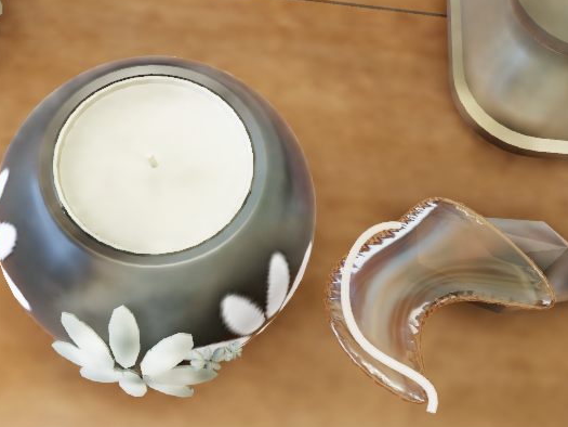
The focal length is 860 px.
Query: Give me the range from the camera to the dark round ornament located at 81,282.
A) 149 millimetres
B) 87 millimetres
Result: A
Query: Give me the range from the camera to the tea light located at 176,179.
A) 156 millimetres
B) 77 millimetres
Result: A
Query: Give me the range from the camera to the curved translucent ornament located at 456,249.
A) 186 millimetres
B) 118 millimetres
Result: A
